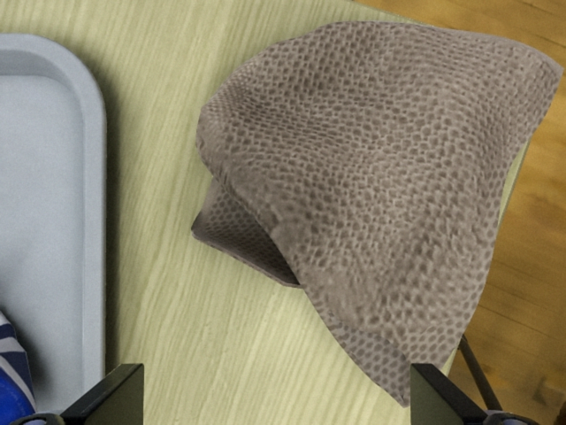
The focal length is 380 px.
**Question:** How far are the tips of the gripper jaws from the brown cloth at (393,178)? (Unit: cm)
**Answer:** 10.5 cm

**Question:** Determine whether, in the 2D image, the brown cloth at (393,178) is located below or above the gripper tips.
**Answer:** Above

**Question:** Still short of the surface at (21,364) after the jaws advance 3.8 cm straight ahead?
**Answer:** Yes

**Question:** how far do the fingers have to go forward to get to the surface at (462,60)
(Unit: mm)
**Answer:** 52 mm

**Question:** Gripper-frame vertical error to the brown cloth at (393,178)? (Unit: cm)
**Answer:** Up: 7.7 cm

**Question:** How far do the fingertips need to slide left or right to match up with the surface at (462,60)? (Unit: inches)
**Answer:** Right: 3.6 in

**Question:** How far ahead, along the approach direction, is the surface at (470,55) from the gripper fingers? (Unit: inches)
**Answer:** 2.1 in

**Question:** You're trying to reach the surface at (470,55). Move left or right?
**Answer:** Right

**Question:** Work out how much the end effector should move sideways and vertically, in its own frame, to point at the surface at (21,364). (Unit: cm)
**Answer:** Left: 14.9 cm and down: 2.5 cm

